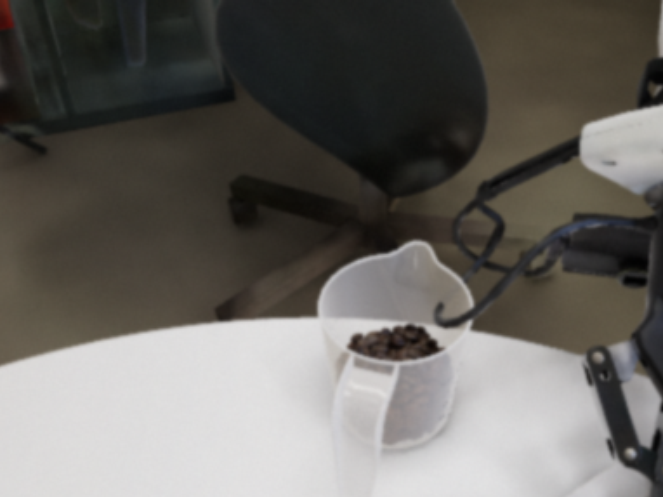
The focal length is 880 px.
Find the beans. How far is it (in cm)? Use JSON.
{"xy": [417, 348], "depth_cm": 50.6}
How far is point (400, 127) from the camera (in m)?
1.177
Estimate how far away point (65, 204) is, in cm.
181.1
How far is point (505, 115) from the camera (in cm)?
209.7
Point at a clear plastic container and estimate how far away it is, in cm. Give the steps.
Position in the image: (408, 294)
Edges: (331, 380), (461, 365)
Size in pixels = √((461 − 331)² + (380 − 365)²) = 131 px
True size ≈ 7.1 cm
Distance = focal length × true size / size in pixels = 880 × 7.1 / 131 = 47.7 cm
